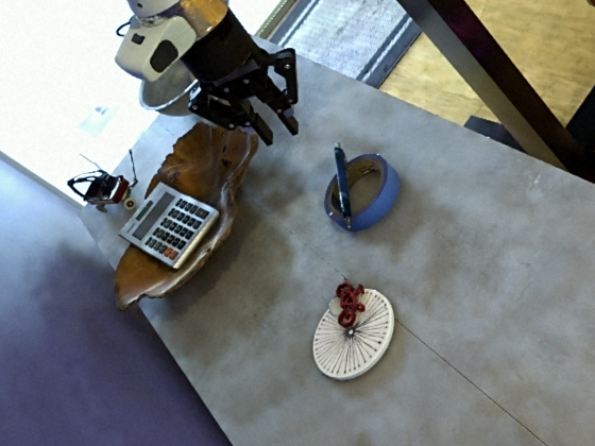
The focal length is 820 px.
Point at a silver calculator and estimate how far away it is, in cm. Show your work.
Position in the image: (162, 228)
Endpoints: (147, 253), (191, 196)
Apparent size = sqrt((191 - 147)^2 + (253 - 196)^2) = 72 px
Actual size: about 10.2 cm
Distance from the camera = focal length * actual size / apparent size = 820 * 10.2 / 72 = 116.2 cm
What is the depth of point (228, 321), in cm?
102.9
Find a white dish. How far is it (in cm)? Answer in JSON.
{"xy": [341, 355], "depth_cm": 86.3}
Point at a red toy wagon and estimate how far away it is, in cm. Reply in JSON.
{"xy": [122, 191], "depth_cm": 134.1}
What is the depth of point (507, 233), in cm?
82.0
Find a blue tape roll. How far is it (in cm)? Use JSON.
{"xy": [390, 174], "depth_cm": 94.9}
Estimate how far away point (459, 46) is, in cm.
140.6
